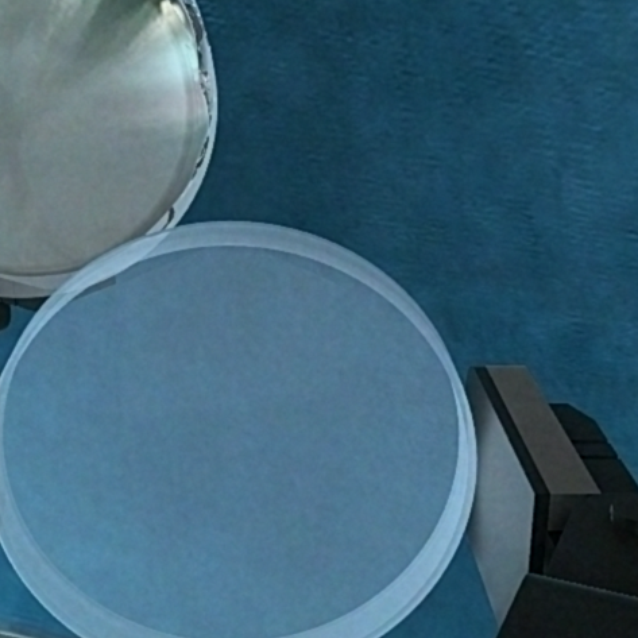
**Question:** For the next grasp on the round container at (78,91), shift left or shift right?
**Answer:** left

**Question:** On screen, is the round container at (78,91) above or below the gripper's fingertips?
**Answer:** The round container at (78,91) appears above the gripper's fingertips in the image.

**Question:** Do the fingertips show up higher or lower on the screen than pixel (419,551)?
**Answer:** The fingertips are higher in the picture.

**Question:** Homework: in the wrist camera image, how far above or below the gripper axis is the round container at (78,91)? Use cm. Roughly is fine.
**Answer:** 4 cm up.

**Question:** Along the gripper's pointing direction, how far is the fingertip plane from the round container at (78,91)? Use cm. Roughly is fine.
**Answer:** Looks like 3 cm.

